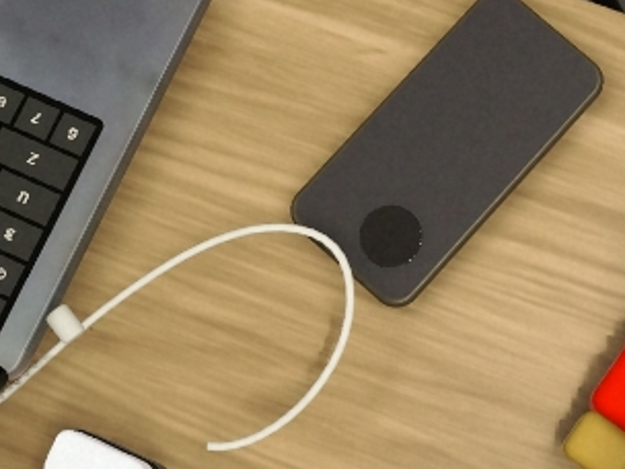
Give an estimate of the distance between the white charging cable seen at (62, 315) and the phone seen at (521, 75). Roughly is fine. Somewhere around 24 centimeters.
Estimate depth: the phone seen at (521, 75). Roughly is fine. Roughly 77 centimeters.
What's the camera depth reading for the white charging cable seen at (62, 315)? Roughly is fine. That's 76 centimeters.
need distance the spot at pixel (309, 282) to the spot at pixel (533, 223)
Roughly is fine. My estimate is 11 centimeters.
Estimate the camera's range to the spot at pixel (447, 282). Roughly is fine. That's 77 centimeters.
